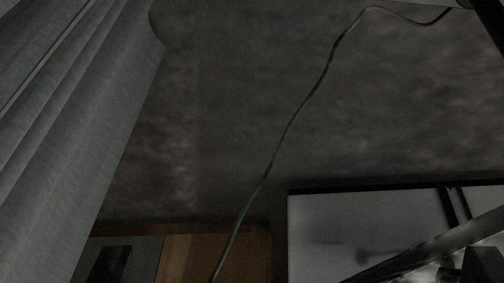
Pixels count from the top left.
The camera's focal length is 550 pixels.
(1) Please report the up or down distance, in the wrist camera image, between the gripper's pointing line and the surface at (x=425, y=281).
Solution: down 17.5 centimetres
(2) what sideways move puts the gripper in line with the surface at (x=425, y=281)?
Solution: right 11.9 centimetres
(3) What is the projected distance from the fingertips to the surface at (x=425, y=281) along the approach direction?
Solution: 21.2 centimetres
